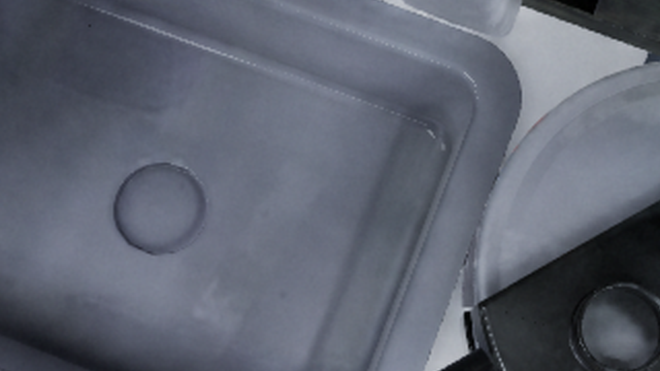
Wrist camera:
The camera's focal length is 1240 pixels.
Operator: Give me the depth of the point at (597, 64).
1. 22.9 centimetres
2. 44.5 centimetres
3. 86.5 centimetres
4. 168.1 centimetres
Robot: 2. 44.5 centimetres
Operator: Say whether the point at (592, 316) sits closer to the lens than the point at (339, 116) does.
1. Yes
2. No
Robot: 1. Yes
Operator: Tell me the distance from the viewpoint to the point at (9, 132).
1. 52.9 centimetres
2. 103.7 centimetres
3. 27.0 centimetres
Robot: 1. 52.9 centimetres
